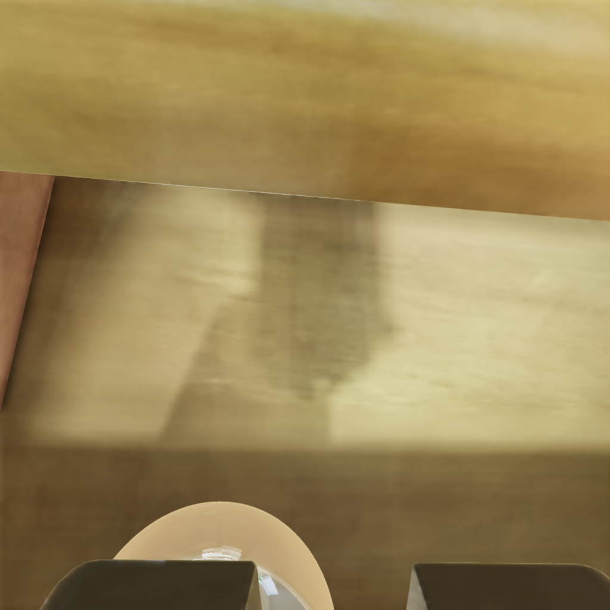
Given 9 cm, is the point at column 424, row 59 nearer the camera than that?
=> yes
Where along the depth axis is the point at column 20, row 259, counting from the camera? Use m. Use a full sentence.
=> The estimated depth of the point at column 20, row 259 from the camera is 0.257 m.
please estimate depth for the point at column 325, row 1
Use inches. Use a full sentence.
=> Measured from the camera, the point at column 325, row 1 is 1.3 in away.
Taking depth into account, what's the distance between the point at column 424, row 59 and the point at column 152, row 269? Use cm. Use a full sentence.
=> The distance of the point at column 424, row 59 from the point at column 152, row 269 is about 26.5 cm.
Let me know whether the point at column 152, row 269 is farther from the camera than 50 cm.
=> no
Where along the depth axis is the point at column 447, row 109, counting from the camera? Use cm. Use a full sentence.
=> From the viewpoint of this photo, the point at column 447, row 109 is 4.2 cm away.
